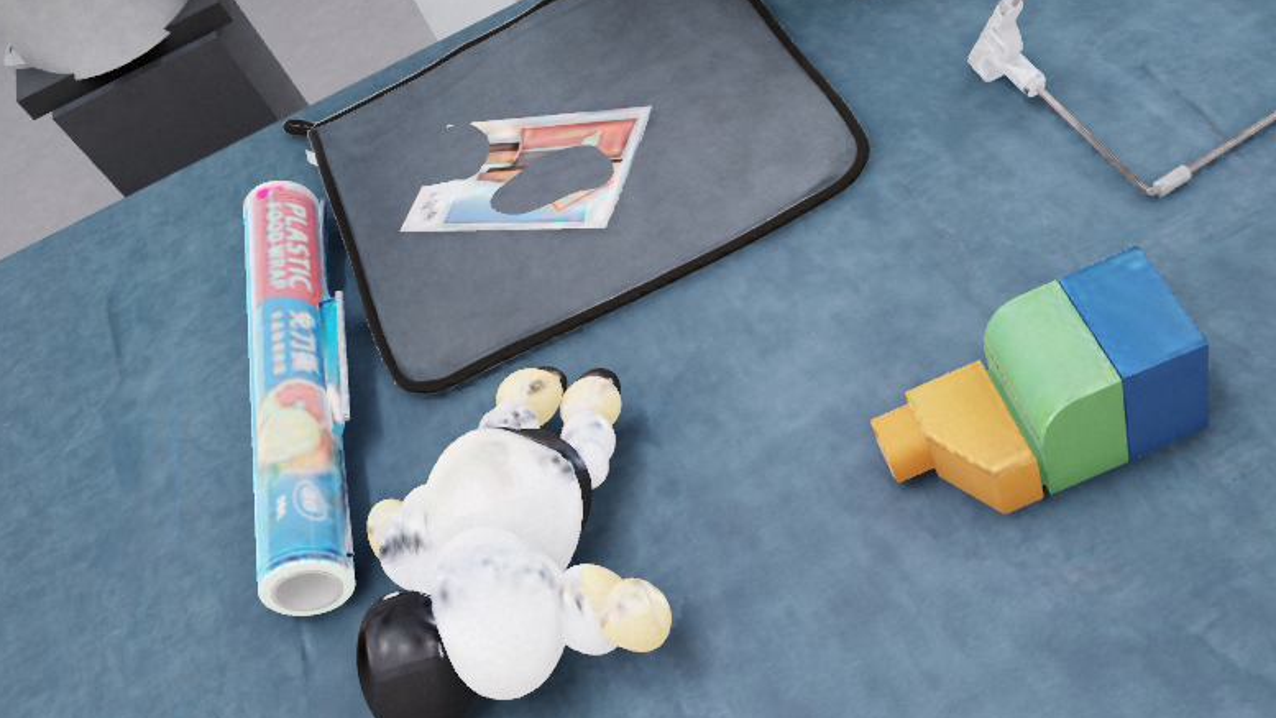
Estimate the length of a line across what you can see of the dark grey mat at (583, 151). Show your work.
Real size ≈ 30.0 cm
Opposite edges: (351, 263), (799, 49)
Size in pixels = √((799 - 351)² + (263 - 49)²) = 496 px
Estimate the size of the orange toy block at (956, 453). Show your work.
Real size ≈ 6.2 cm
Opposite edges: (898, 482), (1016, 424)
Size in pixels = √((1016 - 898)² + (482 - 424)²) = 131 px
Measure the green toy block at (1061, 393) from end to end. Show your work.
Real size ≈ 8.6 cm
Opposite edges: (1015, 297), (1100, 473)
Size in pixels = √((1100 - 1015)² + (473 - 297)²) = 195 px
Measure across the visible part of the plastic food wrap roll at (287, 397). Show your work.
Real size ≈ 5.3 cm
Opposite edges: (251, 399), (348, 396)
Size in pixels = √((348 - 251)² + (399 - 396)²) = 97 px
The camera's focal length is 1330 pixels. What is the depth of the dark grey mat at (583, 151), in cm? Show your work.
Depth = focal length × real size / size in pixels = 1330 × 30.0 / 496 = 80.4 cm
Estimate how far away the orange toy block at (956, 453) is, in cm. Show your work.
Depth = focal length × real size / size in pixels = 1330 × 6.2 / 131 = 62.9 cm
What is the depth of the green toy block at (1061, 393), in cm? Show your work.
Depth = focal length × real size / size in pixels = 1330 × 8.6 / 195 = 58.7 cm
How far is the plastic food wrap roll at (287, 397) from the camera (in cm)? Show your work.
Depth = focal length × real size / size in pixels = 1330 × 5.3 / 97 = 72.7 cm
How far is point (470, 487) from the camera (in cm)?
58.2
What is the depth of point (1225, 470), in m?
0.575
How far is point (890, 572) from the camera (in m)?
0.592
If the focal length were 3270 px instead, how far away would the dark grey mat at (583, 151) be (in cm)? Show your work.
Depth = focal length × real size / size in pixels = 3270 × 30.0 / 496 = 197.8 cm
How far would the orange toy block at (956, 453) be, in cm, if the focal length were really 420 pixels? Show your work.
Depth = focal length × real size / size in pixels = 420 × 6.2 / 131 = 19.9 cm
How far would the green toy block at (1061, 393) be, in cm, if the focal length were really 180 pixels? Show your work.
Depth = focal length × real size / size in pixels = 180 × 8.6 / 195 = 7.9 cm
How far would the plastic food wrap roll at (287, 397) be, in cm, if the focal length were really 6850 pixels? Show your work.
Depth = focal length × real size / size in pixels = 6850 × 5.3 / 97 = 374.3 cm
